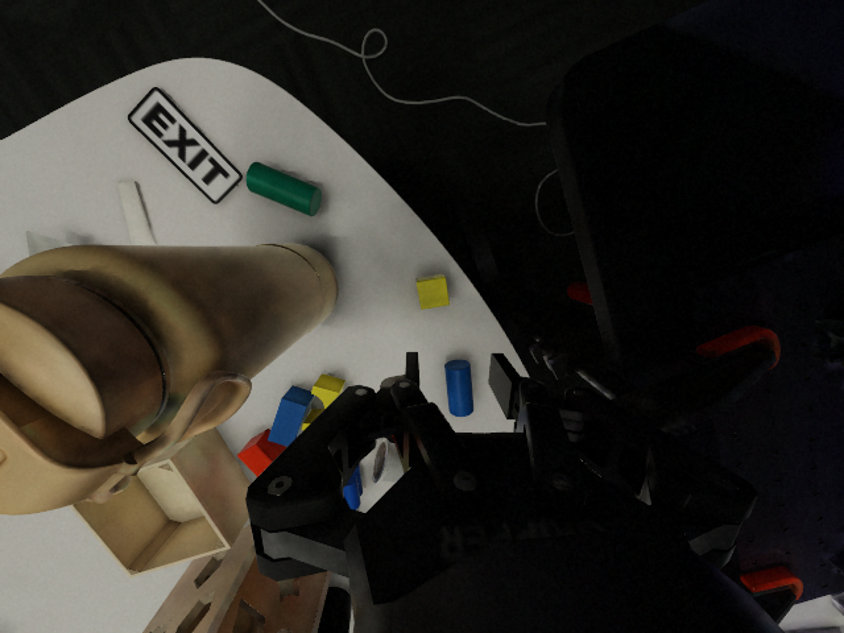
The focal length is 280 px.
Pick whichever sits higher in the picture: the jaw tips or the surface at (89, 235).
the surface at (89, 235)

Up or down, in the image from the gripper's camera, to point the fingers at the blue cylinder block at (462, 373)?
down

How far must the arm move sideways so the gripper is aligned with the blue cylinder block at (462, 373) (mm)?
29 mm to the right

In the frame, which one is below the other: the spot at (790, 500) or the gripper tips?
the spot at (790, 500)

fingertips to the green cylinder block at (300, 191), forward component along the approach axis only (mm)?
125 mm

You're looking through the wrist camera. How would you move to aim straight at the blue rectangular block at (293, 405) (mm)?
160 mm to the left; 104 mm down

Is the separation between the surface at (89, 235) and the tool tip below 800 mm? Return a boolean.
true

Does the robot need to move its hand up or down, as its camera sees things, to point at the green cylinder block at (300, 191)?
up

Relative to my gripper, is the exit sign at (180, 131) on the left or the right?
left

